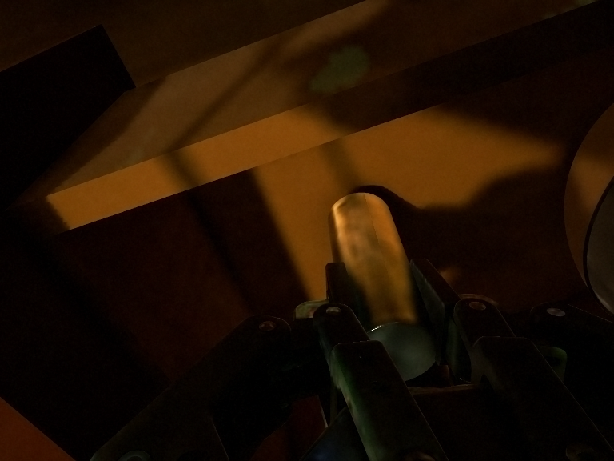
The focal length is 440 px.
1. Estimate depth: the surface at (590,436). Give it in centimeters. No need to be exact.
7 centimeters
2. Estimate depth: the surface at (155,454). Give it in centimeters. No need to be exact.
8 centimeters
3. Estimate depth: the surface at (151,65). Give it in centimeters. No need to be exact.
86 centimeters
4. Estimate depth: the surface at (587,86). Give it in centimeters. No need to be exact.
19 centimeters
